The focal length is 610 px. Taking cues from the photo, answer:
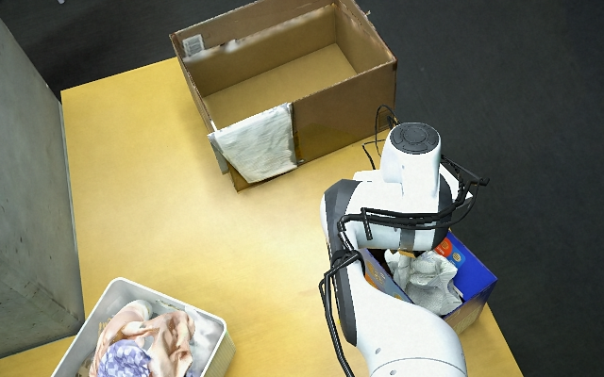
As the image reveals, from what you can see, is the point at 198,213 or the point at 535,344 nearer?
the point at 198,213

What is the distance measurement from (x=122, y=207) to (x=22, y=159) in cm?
29.6

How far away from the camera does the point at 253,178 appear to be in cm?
154.1

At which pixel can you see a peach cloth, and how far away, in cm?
[168,358], 116.1 cm

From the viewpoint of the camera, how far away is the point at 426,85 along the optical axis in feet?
8.70

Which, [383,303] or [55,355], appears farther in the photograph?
[55,355]

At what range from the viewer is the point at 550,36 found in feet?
8.92

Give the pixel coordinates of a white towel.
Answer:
(245, 150)

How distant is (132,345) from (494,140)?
178.5 centimetres

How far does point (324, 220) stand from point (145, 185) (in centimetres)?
91.3

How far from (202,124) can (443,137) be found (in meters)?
1.16

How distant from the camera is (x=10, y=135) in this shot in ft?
4.53

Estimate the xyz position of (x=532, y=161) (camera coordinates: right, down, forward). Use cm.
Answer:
(91.1, -10.6, 240.0)

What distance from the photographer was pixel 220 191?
1.61 m

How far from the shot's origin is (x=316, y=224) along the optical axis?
152.8cm

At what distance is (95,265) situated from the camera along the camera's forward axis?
5.036 feet

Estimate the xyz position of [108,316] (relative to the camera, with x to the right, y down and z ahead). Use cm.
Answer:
(-42.9, 28.3, 134.6)

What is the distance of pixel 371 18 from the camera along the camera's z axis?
2891 mm
